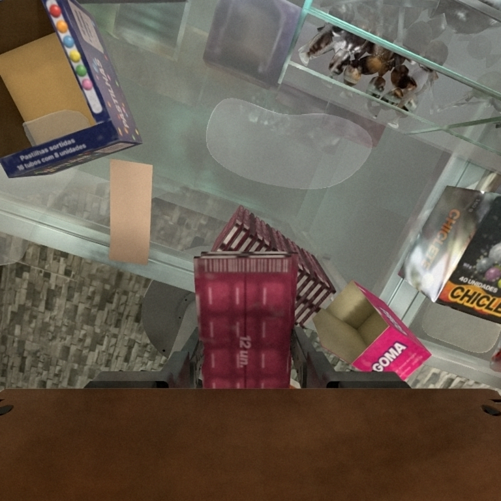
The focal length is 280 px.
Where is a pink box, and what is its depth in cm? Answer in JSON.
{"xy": [356, 332], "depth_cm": 37.9}
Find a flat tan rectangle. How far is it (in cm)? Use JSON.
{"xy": [135, 182], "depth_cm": 32.7}
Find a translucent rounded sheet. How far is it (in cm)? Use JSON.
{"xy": [320, 147], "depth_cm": 30.6}
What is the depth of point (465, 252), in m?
0.278
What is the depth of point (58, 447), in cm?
6.6
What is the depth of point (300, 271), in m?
0.253
